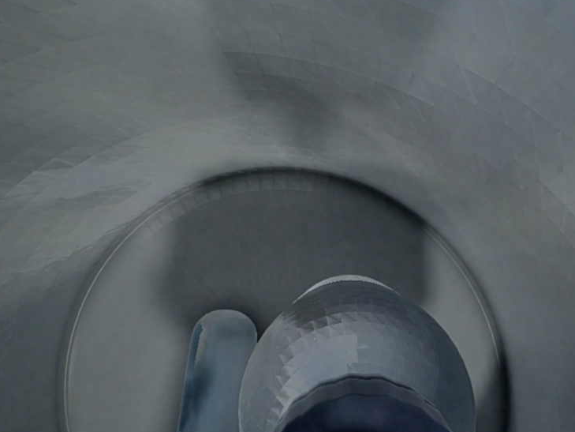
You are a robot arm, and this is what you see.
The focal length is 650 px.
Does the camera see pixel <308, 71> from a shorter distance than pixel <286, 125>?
Yes
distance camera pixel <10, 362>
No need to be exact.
Maybe 11 inches.
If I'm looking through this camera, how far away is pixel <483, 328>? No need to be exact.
It's about 12 inches away.
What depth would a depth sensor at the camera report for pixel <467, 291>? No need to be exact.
It's 12 inches away.
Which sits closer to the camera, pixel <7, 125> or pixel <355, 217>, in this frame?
Pixel <7, 125> is in front.
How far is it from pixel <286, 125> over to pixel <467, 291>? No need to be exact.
I get 5 inches.
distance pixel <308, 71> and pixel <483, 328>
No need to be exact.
I'd say 7 inches.
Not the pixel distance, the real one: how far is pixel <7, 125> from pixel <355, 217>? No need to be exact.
Roughly 7 inches.
